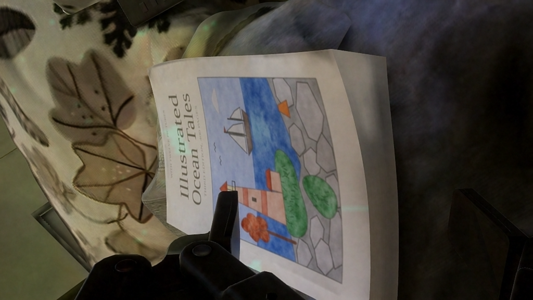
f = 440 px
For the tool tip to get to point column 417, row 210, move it 5.5 centimetres right, 3.6 centimetres down and 6.0 centimetres forward.
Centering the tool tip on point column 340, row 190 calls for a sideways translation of 0.5 centimetres right.
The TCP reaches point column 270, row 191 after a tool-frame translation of 2.5 centimetres left, 2.5 centimetres down and 6.3 centimetres forward.
